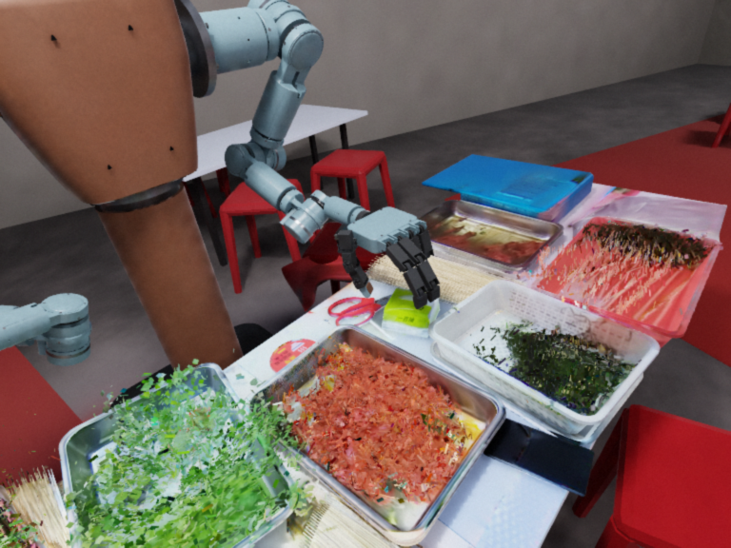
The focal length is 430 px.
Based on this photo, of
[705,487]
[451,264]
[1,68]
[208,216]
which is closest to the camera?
[1,68]

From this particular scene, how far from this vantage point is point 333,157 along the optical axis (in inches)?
88.28

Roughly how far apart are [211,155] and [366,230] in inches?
63.61

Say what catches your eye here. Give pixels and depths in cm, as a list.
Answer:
- black phone (534, 448): 62.6 cm

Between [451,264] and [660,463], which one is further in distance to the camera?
[451,264]

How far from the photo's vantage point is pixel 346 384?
2.460ft

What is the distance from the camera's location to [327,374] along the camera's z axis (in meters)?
0.80

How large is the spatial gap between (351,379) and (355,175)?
1467 mm

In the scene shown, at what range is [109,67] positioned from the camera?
0.62 m

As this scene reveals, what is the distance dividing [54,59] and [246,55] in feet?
1.07

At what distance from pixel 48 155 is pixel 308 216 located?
0.44 m

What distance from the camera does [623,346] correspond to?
732 millimetres

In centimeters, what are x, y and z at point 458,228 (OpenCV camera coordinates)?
(26.4, -12.9, 122.2)

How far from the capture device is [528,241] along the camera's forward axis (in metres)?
1.13

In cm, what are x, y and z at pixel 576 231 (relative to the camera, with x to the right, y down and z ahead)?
(54.9, -11.0, 111.9)

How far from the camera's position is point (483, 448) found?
606mm

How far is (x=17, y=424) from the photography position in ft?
4.90

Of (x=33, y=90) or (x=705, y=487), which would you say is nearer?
(x=33, y=90)
